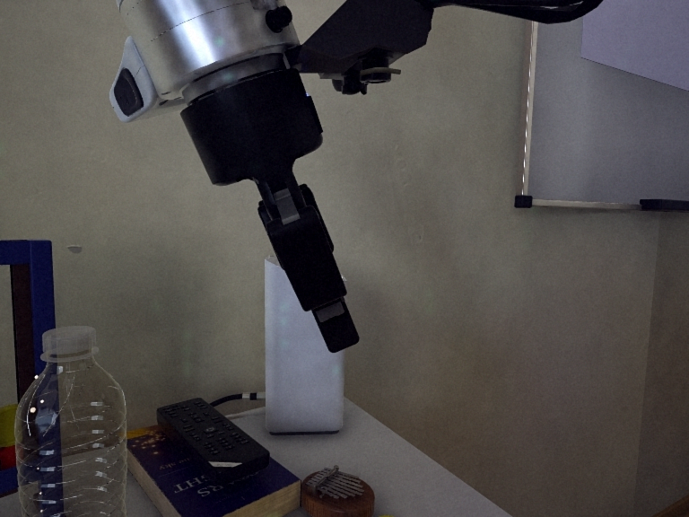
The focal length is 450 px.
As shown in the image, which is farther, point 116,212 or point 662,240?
point 662,240

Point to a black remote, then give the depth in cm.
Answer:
(197, 428), 44.9 cm

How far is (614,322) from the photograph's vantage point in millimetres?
1096

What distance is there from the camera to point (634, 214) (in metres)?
1.094

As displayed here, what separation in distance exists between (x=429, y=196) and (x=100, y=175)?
19.68 inches

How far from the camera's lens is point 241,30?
222mm

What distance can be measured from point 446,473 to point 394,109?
1.739 ft

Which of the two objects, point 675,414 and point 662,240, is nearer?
point 662,240

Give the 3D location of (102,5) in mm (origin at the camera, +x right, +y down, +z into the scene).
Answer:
(-276, -289, 509)

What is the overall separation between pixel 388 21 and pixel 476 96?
657 millimetres

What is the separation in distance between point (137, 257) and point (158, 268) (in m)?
0.028

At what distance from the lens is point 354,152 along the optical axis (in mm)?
690

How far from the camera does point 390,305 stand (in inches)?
29.64

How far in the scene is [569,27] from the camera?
2.918 ft

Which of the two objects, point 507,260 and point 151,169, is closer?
point 151,169

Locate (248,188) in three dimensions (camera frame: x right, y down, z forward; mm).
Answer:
(-133, -96, 613)

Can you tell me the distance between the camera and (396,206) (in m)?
0.738

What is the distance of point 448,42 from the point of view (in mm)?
758

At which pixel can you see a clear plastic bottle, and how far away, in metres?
(67,475), 0.265 metres
